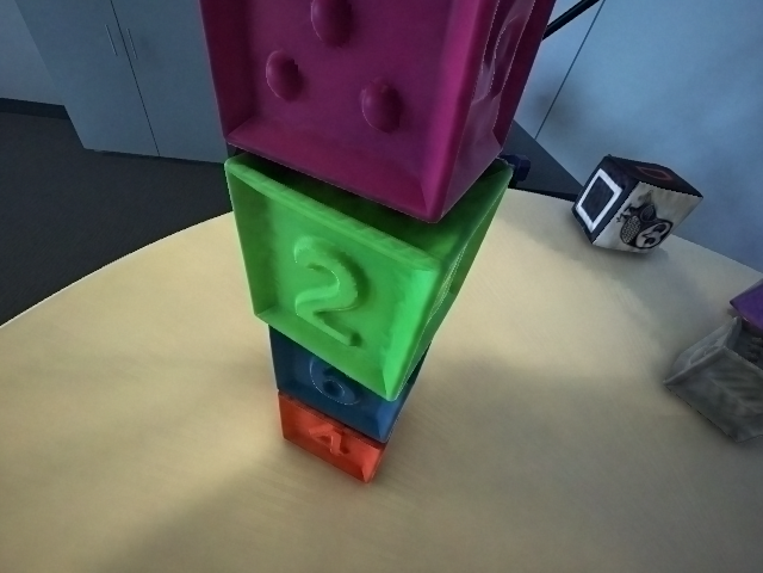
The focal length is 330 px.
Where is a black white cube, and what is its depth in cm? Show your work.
Position in the image: (614, 213)
Edge pixels: (600, 246), (662, 166)
Size in pixels = √((662 − 600)² + (246 − 166)²) = 101 px
Real size ≈ 11.8 cm
Distance = focal length × real size ÷ size in pixels = 330 × 11.8 ÷ 101 = 38.6 cm
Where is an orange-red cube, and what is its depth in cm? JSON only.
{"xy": [306, 435], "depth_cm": 17.8}
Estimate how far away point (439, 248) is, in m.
0.063
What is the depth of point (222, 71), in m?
0.066
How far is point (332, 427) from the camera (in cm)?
15.3
